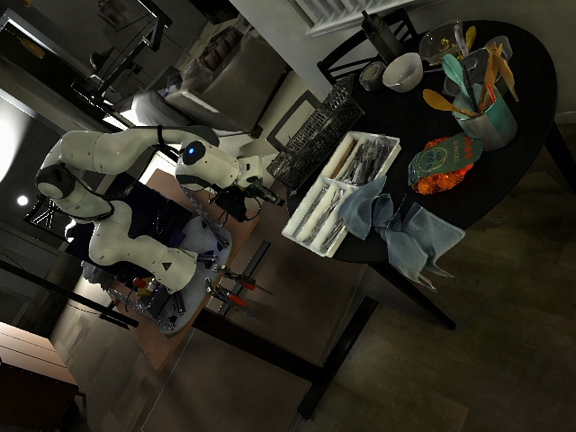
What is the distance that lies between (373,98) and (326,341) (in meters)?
1.238

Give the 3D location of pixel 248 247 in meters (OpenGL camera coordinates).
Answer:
(-0.283, -0.229, -3.227)

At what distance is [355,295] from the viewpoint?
2.384 metres

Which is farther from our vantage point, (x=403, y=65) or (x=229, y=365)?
(x=229, y=365)

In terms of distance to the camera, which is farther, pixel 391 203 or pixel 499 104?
pixel 391 203

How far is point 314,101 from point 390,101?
302mm

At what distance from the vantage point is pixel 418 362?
1978mm

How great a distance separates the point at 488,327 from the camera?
73.29 inches

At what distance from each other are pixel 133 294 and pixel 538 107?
173.2 cm

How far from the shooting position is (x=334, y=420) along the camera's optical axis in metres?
2.095

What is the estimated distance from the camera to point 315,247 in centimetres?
163.8

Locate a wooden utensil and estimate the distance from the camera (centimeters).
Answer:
(490, 75), 125.3 centimeters

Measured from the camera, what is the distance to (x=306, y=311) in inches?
100.25

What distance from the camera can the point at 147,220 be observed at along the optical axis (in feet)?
6.407

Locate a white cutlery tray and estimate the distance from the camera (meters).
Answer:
[301, 218], 1.801 meters

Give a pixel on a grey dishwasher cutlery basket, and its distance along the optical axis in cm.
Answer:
(319,105), 185.1 cm

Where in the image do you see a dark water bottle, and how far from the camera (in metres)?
(378,37), 1.776 metres

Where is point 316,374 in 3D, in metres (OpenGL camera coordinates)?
(0.134, -0.758, -2.155)

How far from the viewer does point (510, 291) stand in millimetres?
1877

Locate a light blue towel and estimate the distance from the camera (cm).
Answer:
(418, 227), 140.1 cm

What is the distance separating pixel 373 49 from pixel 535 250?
1.191 metres

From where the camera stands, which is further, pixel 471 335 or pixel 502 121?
pixel 471 335
